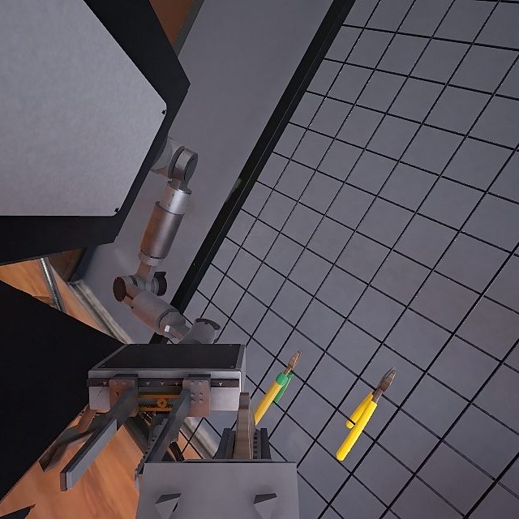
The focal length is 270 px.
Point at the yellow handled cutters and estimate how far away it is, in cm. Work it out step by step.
Pixel: (348, 443)
Edge pixels: (336, 456), (389, 369)
Size in pixels = sqrt((389 - 336)^2 + (456 - 369)^2) = 102 px
True size: about 15.7 cm
Depth = focal length * true size / size in pixels = 270 * 15.7 / 102 = 41.6 cm
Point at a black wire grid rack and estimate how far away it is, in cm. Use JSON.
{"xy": [338, 6], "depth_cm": 51.8}
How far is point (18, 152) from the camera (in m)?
0.17
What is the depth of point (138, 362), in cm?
29.9
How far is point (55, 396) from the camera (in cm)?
34.6
